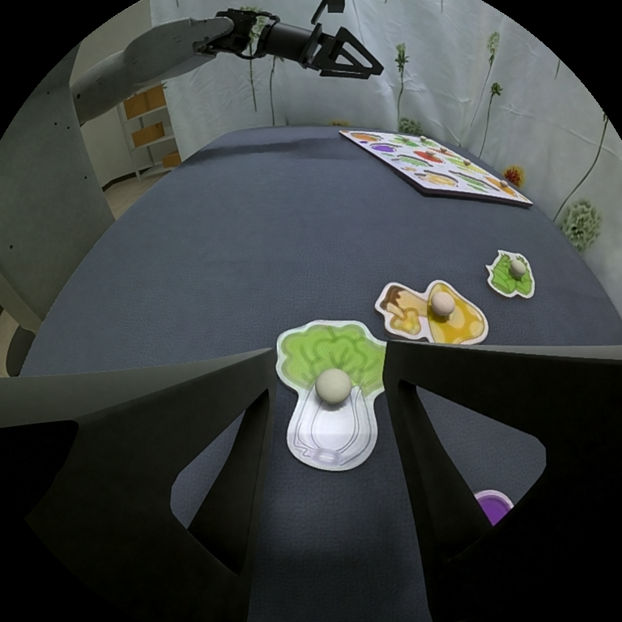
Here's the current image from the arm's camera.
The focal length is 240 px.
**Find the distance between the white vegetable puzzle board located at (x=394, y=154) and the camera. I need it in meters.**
0.290 meters

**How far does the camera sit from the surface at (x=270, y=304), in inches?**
5.0 inches

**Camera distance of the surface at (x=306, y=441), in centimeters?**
8.1 centimeters

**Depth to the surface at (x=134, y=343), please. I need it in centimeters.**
11.0 centimeters

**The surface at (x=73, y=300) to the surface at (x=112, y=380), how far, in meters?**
0.206 meters

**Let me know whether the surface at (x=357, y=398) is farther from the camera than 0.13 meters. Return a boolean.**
false

